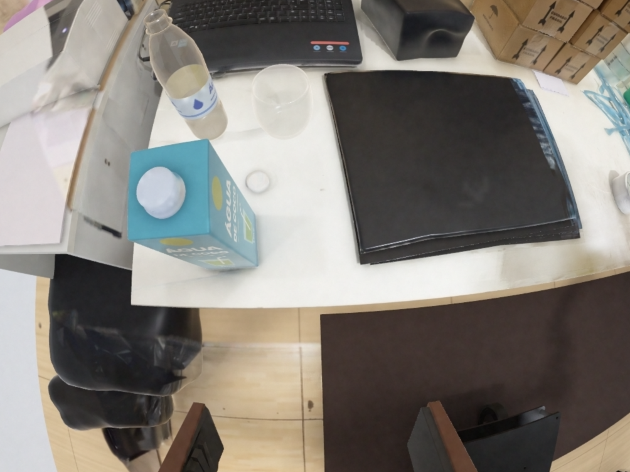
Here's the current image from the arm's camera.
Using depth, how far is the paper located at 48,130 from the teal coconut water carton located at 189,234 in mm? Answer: 452 millimeters
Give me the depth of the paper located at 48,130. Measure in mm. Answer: 359 millimeters
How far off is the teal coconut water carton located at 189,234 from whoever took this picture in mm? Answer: 207 millimeters
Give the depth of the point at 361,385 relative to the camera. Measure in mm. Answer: 1004 millimeters
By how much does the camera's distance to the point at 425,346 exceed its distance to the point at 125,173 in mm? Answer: 560 millimeters
